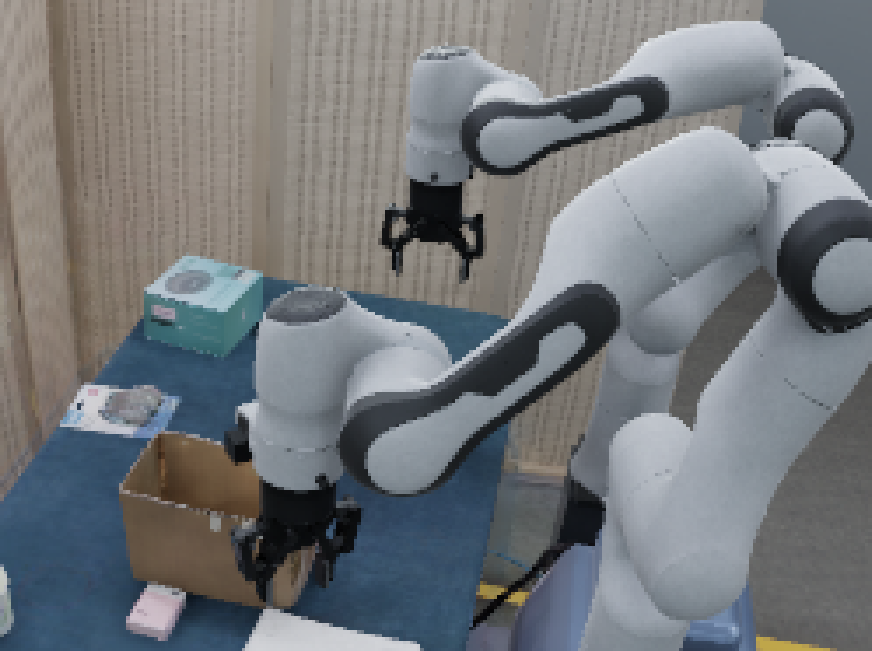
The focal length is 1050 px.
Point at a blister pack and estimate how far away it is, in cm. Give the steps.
Position in the image: (155, 411)
Opposite edges: (67, 411), (174, 411)
Span in the image = 174 − 67 = 107 px
Real span ≈ 17.7 cm
Depth = focal length × real span ÷ span in the image = 1050 × 17.7 ÷ 107 = 173.7 cm
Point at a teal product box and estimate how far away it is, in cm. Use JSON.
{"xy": [183, 306], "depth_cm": 179.7}
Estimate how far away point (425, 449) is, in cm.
83.1
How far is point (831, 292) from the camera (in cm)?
75.6
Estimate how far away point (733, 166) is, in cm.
77.5
